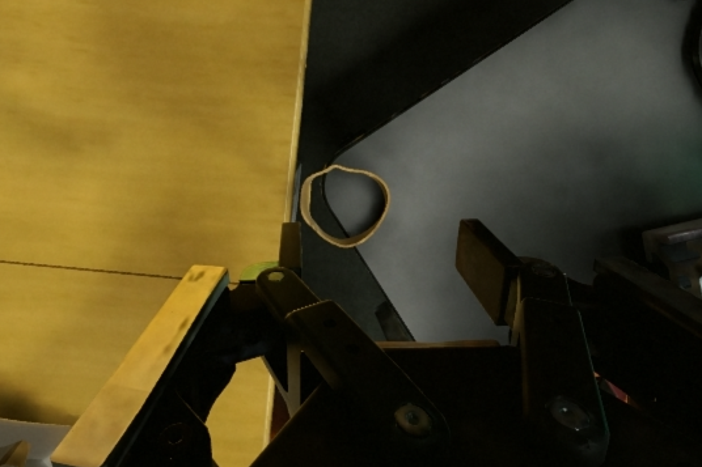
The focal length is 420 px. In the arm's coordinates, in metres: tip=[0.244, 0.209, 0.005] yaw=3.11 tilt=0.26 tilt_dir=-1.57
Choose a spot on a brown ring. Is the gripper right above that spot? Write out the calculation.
Brown ring: at (347, 242)
Spot straight below the gripper: (362, 220)
Offset right in the picture ≈ -0.008 m
Offset up in the picture ≈ -0.010 m
Picture right, in the arm's axes = (cos(yaw), sin(yaw)) = (cos(3.11), sin(3.11)) = (-1.000, 0.032)
Picture up, in the arm's axes = (-sin(yaw), cos(yaw)) = (-0.032, -1.000)
Move = offset right × picture right + offset up × picture up = -0.008 × (-1.000, 0.032) + (-0.010) × (-0.032, -1.000) = (0.008, 0.010) m
New position = tip + move = (0.244, 0.209) + (0.008, 0.010) = (0.252, 0.219) m
Length of the move = √(0.008² + 0.010²) = 0.013 m
Lined up (within 0.02 m)? 0.013 < 0.02, so yes
